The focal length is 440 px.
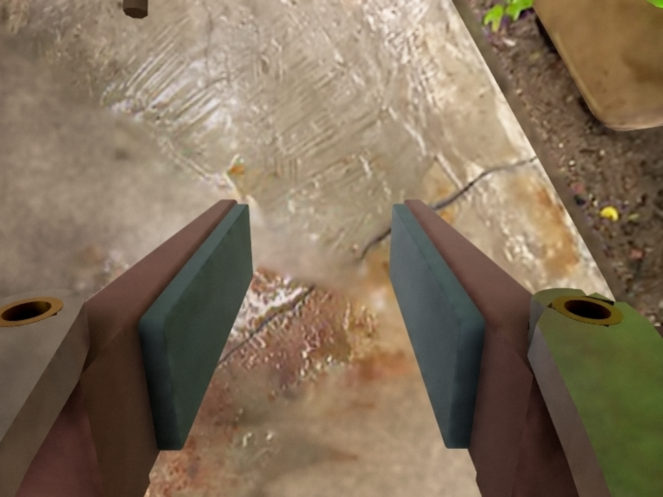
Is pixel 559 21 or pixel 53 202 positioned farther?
pixel 559 21

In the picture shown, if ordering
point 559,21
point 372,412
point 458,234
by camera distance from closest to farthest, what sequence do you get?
point 458,234
point 372,412
point 559,21

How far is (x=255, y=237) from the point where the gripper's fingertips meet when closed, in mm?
211

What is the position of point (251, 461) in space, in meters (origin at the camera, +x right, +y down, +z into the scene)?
(-0.057, 0.151, 0.314)

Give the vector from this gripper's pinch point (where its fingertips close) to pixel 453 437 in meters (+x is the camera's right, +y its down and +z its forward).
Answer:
(0.019, 0.026, -0.053)

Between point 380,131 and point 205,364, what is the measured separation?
27.1 centimetres

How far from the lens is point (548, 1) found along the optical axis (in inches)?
14.80

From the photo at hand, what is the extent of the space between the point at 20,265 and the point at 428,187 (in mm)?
298

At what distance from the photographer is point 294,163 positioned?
0.315 m

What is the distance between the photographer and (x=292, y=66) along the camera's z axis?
0.316m

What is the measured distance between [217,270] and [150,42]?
1.000 feet

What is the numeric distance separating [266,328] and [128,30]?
0.773 ft

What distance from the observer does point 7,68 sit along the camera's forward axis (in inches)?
12.50

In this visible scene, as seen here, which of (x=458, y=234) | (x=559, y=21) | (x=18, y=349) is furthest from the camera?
(x=559, y=21)

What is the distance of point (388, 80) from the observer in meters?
0.315

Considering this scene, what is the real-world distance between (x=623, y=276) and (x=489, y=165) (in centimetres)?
19.2

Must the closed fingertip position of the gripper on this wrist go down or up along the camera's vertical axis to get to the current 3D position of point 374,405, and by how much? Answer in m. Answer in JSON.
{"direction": "down", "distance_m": 0.113}

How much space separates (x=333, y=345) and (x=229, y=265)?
239mm

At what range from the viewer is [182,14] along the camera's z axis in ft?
1.040

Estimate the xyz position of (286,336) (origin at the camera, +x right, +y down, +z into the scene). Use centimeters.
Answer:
(-3.2, 6.3, 31.5)

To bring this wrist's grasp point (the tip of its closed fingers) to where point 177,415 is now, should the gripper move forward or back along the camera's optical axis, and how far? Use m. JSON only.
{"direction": "back", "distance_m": 0.054}

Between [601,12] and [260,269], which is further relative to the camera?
[601,12]

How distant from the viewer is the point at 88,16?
0.317 m

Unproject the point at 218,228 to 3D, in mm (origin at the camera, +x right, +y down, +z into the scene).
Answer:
(-22, -4, 87)

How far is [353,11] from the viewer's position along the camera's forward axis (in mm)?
316

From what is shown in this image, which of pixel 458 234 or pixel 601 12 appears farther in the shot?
pixel 601 12

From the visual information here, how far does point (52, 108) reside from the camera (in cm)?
31.7
